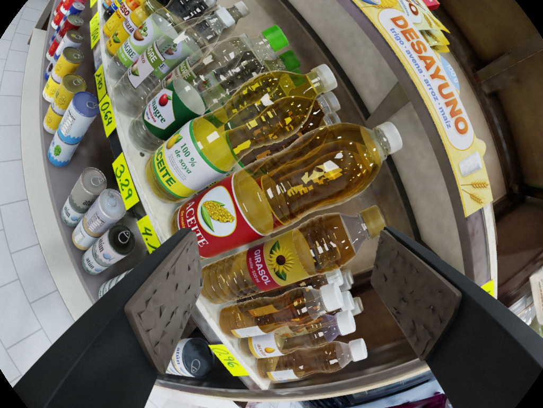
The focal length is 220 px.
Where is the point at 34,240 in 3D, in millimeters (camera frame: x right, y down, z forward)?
(-933, 145, 484)

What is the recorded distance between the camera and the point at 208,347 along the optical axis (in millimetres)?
375

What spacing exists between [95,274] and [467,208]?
0.650 m

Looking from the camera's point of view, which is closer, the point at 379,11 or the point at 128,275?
the point at 128,275

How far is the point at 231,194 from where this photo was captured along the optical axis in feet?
0.694

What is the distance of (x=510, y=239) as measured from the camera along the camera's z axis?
9.64 inches

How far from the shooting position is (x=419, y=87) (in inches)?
5.40

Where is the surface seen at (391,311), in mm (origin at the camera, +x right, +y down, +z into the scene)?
(42, 37, 63)

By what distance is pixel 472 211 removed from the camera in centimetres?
14.0

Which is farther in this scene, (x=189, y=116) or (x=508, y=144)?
(x=508, y=144)

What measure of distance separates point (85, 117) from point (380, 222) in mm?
528

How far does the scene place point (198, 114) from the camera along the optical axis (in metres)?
0.239

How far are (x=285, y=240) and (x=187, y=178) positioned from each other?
0.125 m

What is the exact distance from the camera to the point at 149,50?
0.192m

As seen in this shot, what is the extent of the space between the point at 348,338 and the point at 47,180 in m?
0.759

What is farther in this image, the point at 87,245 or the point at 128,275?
the point at 87,245

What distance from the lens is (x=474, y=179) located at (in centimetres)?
13.5
